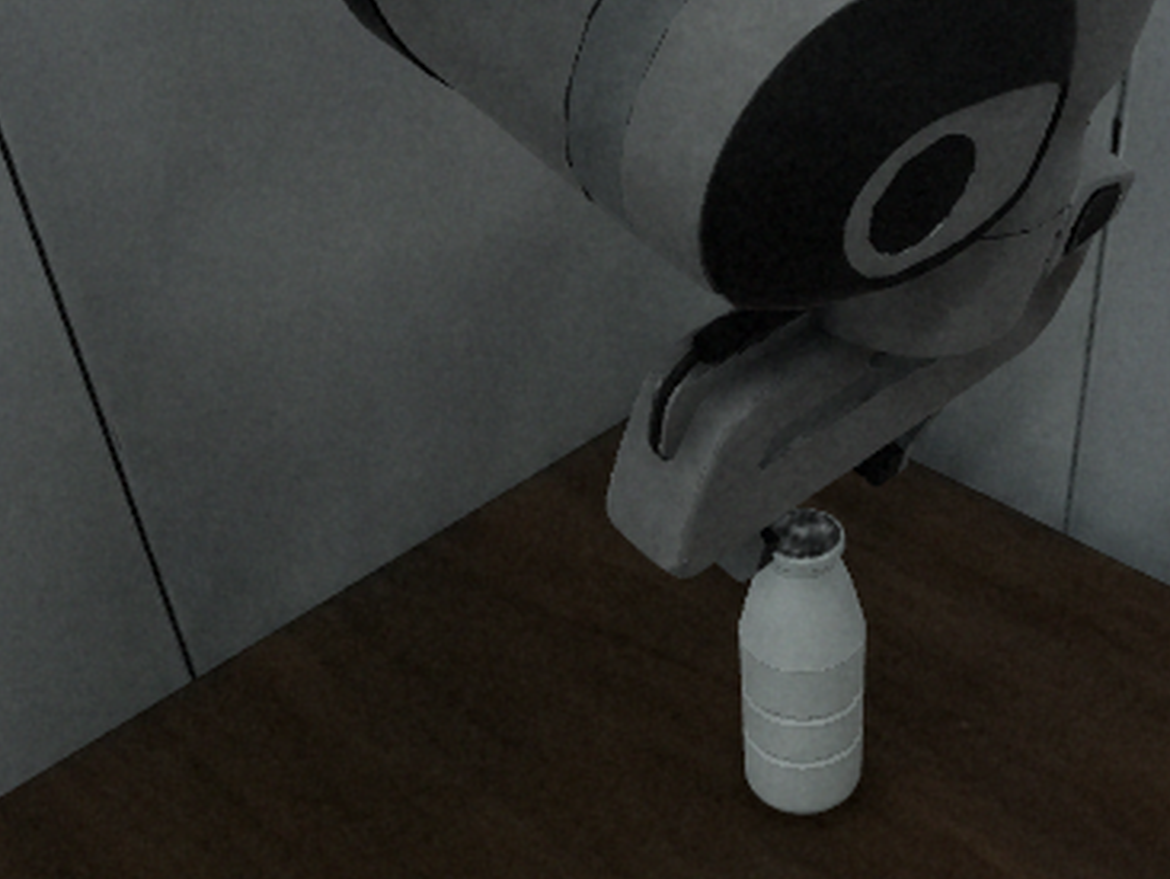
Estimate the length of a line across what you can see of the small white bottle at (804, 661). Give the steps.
Actual size ≈ 4.8 cm
Edge pixels: (741, 661), (862, 661)
Size in the image = 862 - 741 = 121 px
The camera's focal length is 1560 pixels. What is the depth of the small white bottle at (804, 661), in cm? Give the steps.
Distance = focal length * actual size / size in the image = 1560 * 4.8 / 121 = 61.9 cm
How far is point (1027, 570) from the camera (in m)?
0.78
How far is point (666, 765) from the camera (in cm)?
69.4
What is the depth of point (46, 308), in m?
0.63
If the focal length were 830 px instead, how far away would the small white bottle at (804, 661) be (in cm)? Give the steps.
Distance = focal length * actual size / size in the image = 830 * 4.8 / 121 = 32.9 cm
